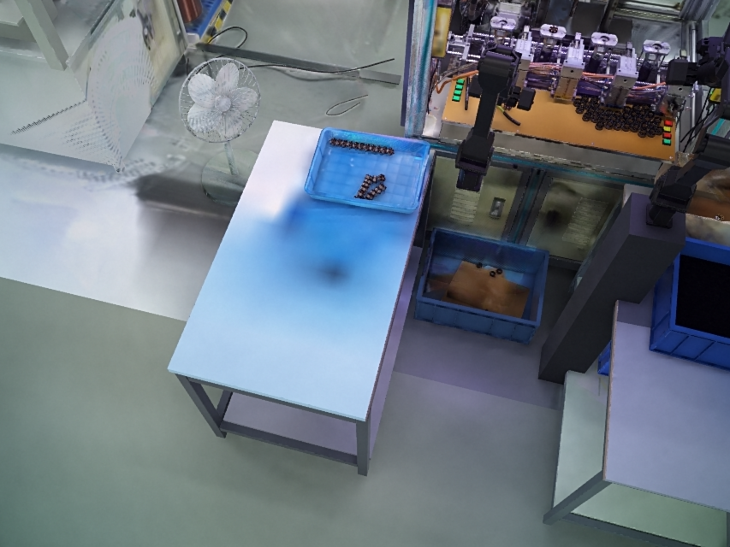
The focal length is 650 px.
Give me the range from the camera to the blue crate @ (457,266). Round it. 2.9 metres
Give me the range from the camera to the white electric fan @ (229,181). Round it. 3.1 metres
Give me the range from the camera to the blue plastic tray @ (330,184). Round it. 2.2 metres
